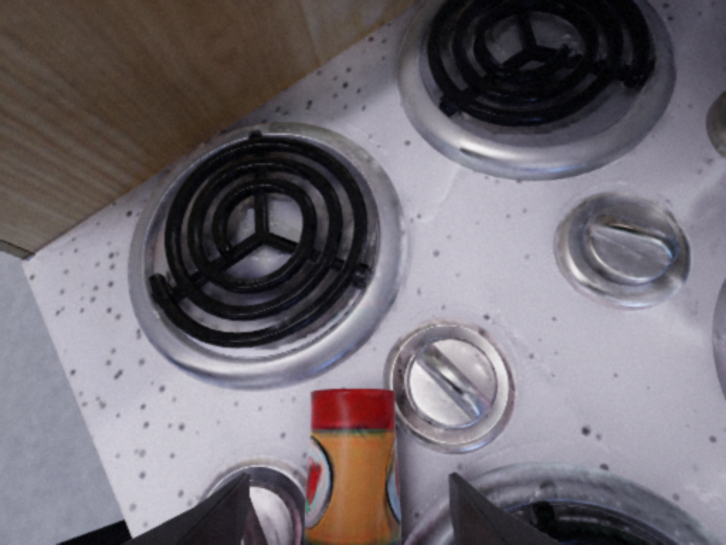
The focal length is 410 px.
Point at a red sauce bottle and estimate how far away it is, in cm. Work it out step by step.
Pixel: (352, 505)
Edge pixels: (308, 466), (398, 466)
Size in the image = 398 - 308 = 90 px
Actual size: about 3.1 cm
Distance = focal length * actual size / size in the image = 410 * 3.1 / 90 = 14.1 cm
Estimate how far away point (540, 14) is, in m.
0.218
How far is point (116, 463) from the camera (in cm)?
17.6
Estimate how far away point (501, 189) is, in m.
0.195
